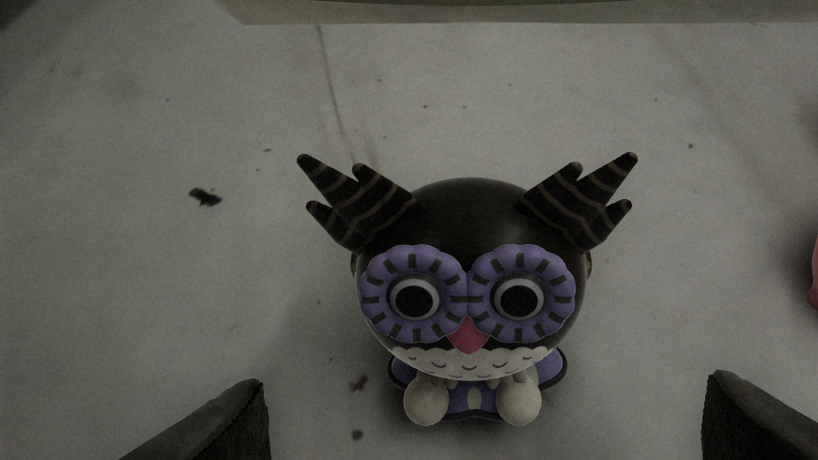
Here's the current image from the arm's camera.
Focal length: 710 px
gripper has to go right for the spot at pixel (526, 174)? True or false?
True

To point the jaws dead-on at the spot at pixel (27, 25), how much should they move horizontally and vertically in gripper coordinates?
In the gripper's frame, pointing the fingers straight at the spot at pixel (27, 25) calls for a shift of 0.135 metres left and 0.033 metres up.

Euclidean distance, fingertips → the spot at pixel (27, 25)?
The straight-line distance between the gripper tips and the spot at pixel (27, 25) is 0.191 metres.

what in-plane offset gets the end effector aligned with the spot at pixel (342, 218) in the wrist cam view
In the wrist camera view, aligning the jaws with the spot at pixel (342, 218) takes a move of 0.022 metres left and 0.026 metres up.

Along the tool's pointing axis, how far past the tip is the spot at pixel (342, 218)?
The gripper's remaining advance to be level with the spot at pixel (342, 218) is 0.014 metres.

